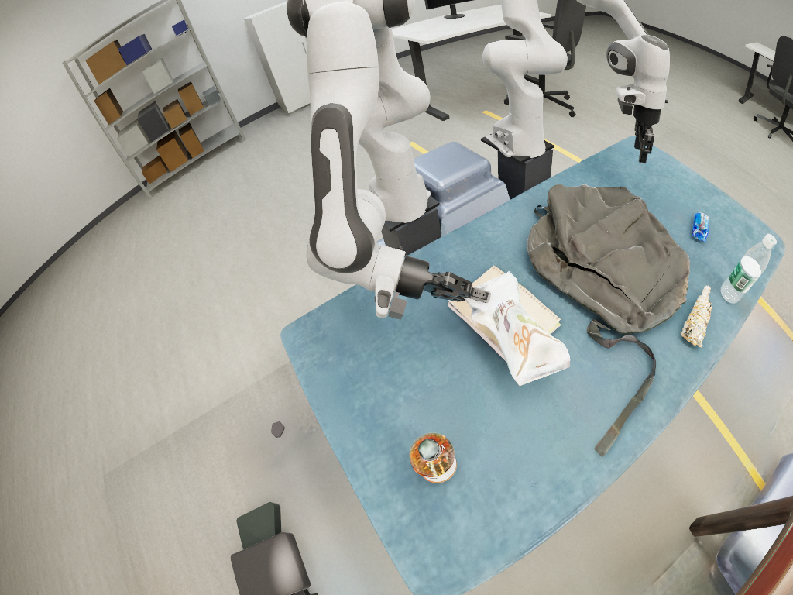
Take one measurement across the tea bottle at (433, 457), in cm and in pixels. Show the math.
True span ≈ 6.6 cm
Opposite edges: (409, 457), (455, 457)
Span in the image = 455 - 409 = 46 px
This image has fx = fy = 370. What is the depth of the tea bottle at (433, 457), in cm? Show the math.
Depth = focal length · true span / span in the image = 370 · 6.6 / 46 = 53.1 cm
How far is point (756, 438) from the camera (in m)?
0.979
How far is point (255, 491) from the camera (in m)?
1.357
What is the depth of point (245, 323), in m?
1.924
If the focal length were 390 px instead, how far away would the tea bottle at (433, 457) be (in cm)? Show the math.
Depth = focal length · true span / span in the image = 390 · 6.6 / 46 = 56.0 cm
